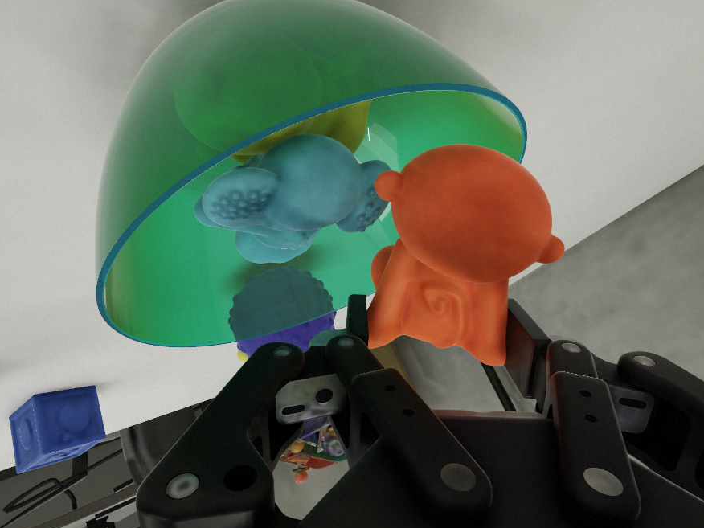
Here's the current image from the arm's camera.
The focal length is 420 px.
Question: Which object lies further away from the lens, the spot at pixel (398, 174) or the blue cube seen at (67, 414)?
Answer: blue cube seen at (67, 414)

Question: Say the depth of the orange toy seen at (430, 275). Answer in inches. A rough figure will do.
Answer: 6

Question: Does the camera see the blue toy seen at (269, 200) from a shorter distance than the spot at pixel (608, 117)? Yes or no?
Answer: Yes.

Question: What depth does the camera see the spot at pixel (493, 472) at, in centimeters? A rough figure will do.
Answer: 8

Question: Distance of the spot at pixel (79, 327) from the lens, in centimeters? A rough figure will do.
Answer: 30

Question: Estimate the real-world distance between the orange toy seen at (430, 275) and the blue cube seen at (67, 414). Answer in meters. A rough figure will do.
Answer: 0.39

